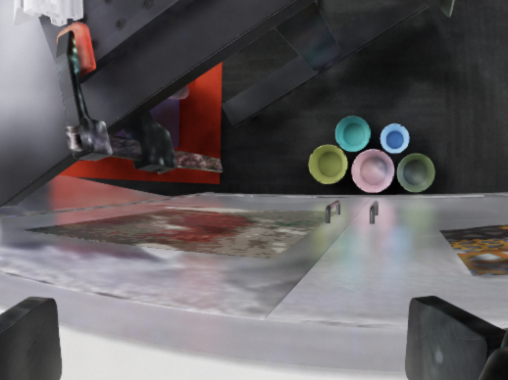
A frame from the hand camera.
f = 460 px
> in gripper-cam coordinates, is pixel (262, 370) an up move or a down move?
down
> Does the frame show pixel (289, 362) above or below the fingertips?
below
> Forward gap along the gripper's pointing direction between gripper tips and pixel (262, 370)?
around 40 millimetres
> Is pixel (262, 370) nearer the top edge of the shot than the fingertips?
no
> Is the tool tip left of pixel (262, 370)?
yes
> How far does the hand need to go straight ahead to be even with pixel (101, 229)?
around 395 millimetres
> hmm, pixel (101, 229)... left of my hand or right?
left
